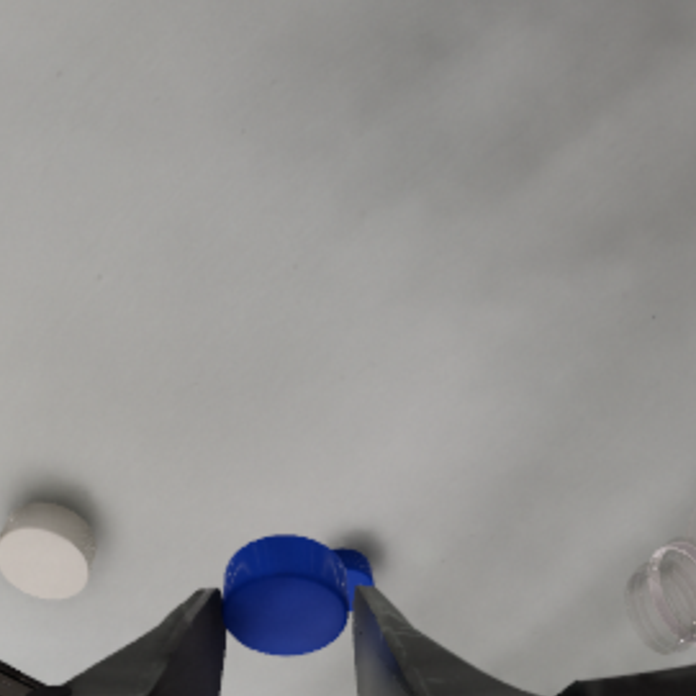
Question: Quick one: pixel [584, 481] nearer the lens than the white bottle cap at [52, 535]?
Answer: no

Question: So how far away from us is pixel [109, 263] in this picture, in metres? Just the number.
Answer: 0.180

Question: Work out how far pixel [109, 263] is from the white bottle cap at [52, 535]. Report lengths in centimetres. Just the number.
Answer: 10.7

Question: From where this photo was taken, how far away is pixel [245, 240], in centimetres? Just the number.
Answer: 18.5

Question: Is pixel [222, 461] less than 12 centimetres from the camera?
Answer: no

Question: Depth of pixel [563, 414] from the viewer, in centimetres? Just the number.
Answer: 22.9

